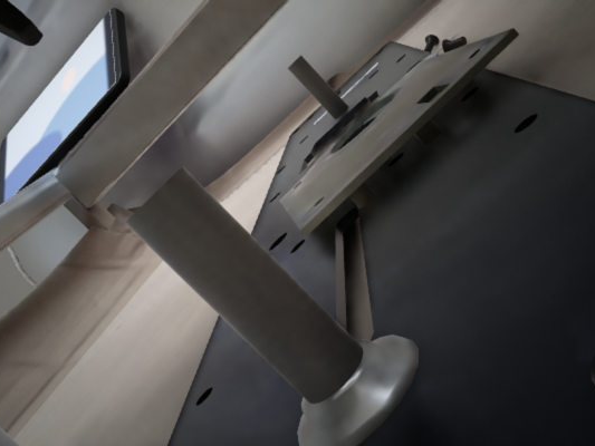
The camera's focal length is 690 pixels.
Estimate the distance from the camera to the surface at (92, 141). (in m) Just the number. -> 0.440
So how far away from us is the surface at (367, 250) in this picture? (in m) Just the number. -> 0.100
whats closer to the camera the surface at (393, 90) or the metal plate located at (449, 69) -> metal plate located at (449, 69)
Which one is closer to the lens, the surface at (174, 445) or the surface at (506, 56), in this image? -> surface at (174, 445)
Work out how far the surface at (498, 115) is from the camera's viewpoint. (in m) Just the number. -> 0.104
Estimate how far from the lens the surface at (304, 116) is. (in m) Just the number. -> 0.423
